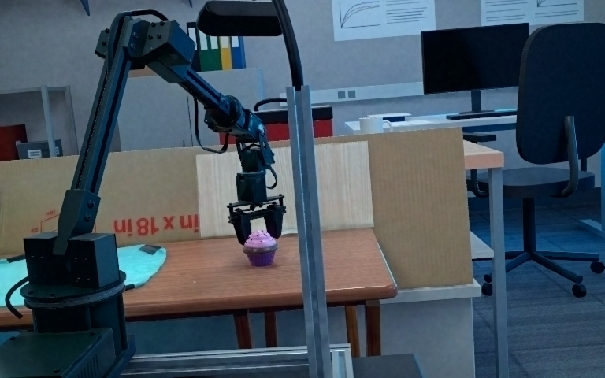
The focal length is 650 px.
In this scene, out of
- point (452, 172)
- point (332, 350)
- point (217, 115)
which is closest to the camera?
point (332, 350)

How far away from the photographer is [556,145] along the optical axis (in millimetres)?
2642

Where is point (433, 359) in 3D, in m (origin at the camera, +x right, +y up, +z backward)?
(0.235, -0.306, -1.157)

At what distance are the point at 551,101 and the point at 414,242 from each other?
1718 mm

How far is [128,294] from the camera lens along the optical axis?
83.4 centimetres

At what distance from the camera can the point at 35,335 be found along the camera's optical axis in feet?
1.980

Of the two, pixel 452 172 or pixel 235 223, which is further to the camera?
pixel 452 172

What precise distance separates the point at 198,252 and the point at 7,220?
36.6cm

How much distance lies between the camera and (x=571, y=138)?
2.604 metres

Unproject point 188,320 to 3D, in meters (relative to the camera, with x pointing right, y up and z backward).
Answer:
(-0.203, -0.233, -1.148)

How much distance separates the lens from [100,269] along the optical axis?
2.008ft

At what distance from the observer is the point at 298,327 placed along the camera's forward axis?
1.149m

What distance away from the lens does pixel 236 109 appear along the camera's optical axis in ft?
2.940

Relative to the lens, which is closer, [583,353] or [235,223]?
[235,223]

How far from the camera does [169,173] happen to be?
112.4 centimetres

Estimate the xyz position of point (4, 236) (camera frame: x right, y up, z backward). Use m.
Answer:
(-0.522, -0.083, -1.131)

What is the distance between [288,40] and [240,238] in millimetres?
496

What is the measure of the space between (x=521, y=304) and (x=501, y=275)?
0.952 meters

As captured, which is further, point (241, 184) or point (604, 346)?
point (604, 346)

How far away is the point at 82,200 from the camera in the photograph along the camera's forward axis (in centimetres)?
63.6

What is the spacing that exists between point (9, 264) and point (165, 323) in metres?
0.278

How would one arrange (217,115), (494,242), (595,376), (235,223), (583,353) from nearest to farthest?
(217,115) < (235,223) < (494,242) < (595,376) < (583,353)

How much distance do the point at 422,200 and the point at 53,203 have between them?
64.4 centimetres
